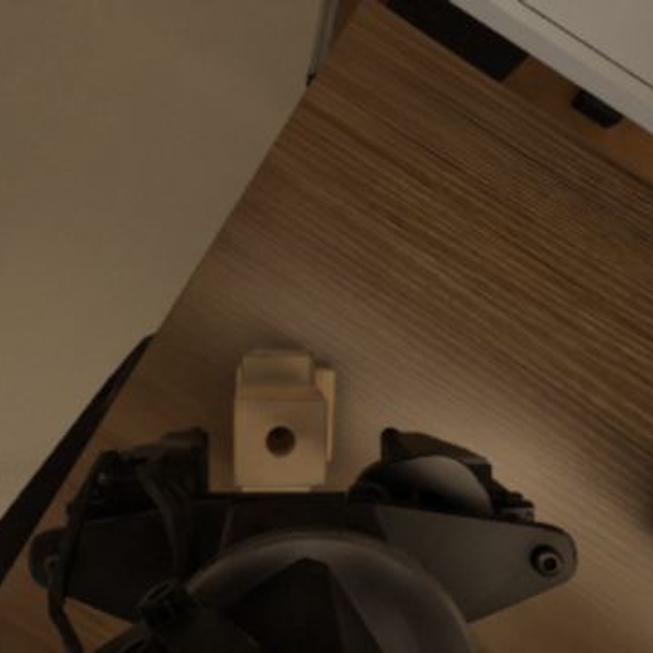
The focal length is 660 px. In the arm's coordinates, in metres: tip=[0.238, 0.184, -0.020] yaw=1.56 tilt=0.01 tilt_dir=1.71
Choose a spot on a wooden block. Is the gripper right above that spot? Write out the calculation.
Wooden block: pixel (298, 412)
Where the gripper would land: (288, 434)
Error right in the image: about 0.003 m
Error up in the image: about 0.012 m
Image right, in the arm's axes = (cos(yaw), sin(yaw)) = (cos(1.56), sin(1.56)) = (0.011, 1.000)
Image up, in the arm's axes = (-sin(yaw), cos(yaw)) = (-1.000, 0.011)
Move = error right * image right + error up * image up = 0.003 * (0.011, 1.000) + 0.012 * (-1.000, 0.011) = (-0.012, 0.003) m
Target = tip + move = (0.238, 0.184) + (-0.012, 0.003) = (0.226, 0.187) m
Distance to move = sqrt((-0.012)^2 + 0.003^2) = 0.012 m
Lined up (within 0.02 m)? 0.012 < 0.02, so yes
